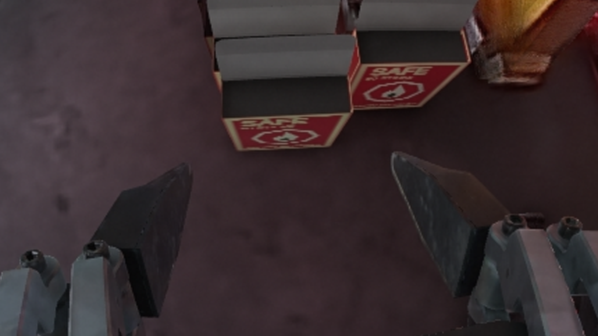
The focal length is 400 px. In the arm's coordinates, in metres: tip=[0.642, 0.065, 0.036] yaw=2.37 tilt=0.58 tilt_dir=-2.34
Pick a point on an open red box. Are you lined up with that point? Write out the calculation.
Open red box: pixel (284, 113)
Spot straight below the gripper: (284, 189)
Offset right in the picture: about 0.000 m
Offset up in the picture: about 0.028 m
Picture right, in the arm's axes = (cos(yaw), sin(yaw)) = (cos(2.37), sin(2.37)) = (-0.717, 0.697)
Picture up, in the arm's axes = (-sin(yaw), cos(yaw)) = (-0.697, -0.717)
Move = offset right * picture right + offset up * picture up = 0.000 * (-0.717, 0.697) + 0.028 * (-0.697, -0.717) = (-0.020, -0.020) m
Target = tip + move = (0.642, 0.065) + (-0.020, -0.020) = (0.622, 0.045) m
Length of the move = sqrt((-0.020)^2 + (-0.020)^2) = 0.028 m
Lined up (within 0.02 m)? 0.028 >= 0.02, so no
